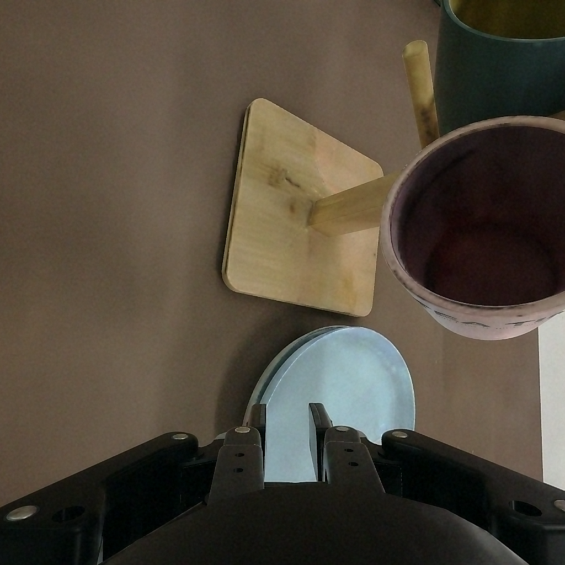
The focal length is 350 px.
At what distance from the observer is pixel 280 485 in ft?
0.305

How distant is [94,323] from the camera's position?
21.6cm

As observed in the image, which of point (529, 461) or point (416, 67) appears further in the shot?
point (529, 461)

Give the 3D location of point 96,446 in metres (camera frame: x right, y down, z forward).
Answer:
(-0.113, 0.099, 0.213)

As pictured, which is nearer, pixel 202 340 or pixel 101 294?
pixel 101 294

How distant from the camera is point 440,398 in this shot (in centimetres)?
42.0

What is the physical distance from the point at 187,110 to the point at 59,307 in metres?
0.161

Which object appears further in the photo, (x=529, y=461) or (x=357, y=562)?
(x=529, y=461)

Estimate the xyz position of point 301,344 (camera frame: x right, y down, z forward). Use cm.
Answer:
(1.6, 5.3, 30.1)

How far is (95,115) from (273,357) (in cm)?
21.0

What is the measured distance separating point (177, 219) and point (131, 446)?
0.499 ft

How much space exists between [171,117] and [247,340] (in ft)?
0.564

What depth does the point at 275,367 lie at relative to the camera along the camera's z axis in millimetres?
285

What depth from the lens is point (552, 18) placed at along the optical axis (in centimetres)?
19.3

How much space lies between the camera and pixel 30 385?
196 mm

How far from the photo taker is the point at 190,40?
0.857ft

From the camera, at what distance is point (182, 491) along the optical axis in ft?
0.358

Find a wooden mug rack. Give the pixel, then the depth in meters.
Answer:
(335, 208), 0.279 meters
